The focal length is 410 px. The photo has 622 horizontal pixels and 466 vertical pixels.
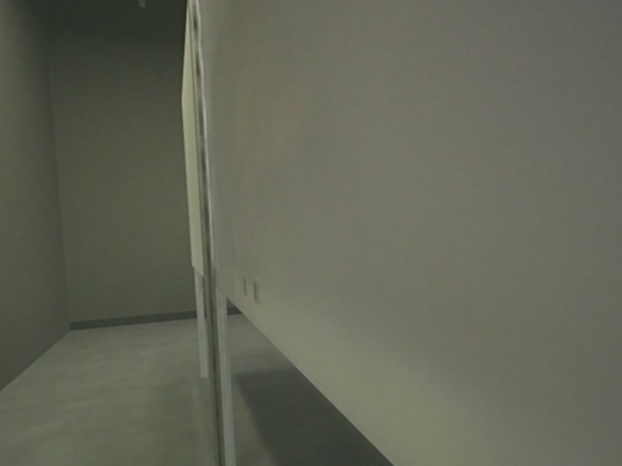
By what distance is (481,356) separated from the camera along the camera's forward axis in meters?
0.143

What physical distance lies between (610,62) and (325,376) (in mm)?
250

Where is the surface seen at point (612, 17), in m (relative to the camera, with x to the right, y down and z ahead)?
(0.070, -0.050, 0.103)

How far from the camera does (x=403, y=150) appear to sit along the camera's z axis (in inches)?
7.48

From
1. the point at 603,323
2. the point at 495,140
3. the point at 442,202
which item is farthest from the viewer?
the point at 442,202

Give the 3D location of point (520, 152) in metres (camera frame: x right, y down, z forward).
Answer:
(0.063, -0.024, 0.128)

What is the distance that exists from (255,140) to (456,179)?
386 millimetres

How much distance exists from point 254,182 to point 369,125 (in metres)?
0.321

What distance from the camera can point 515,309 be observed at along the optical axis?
5.09 inches

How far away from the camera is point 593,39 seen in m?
0.107

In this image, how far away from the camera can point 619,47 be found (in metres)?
0.101

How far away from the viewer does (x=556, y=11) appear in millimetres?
117

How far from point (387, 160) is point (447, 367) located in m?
0.099

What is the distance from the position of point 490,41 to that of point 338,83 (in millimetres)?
129

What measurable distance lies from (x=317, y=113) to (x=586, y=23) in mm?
199

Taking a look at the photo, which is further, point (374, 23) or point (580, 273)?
point (374, 23)

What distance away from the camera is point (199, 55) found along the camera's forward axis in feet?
3.845

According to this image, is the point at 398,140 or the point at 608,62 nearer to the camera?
the point at 608,62

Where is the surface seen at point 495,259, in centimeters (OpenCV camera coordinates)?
(6.1, 0.9, 13.8)

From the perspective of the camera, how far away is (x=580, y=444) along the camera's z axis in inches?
4.27

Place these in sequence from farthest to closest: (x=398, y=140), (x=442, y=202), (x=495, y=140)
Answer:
(x=398, y=140) > (x=442, y=202) > (x=495, y=140)

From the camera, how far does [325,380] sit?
29.7 cm

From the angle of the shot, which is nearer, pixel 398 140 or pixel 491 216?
pixel 491 216
